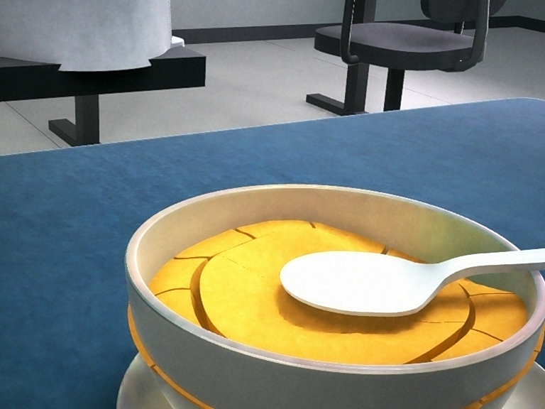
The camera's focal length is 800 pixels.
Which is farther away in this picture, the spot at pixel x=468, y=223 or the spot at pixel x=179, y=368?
The spot at pixel x=468, y=223.
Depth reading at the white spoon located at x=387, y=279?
Approx. 238 mm.
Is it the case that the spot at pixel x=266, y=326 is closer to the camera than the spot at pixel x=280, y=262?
Yes.
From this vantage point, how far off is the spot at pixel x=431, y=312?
Approx. 224 mm.
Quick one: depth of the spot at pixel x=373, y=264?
Approx. 242 mm.
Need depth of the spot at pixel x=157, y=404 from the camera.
Approx. 243 mm.
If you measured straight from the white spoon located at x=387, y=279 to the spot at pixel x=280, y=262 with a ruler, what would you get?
Approx. 34 mm.
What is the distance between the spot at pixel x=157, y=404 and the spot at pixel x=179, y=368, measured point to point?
Approx. 58 mm.
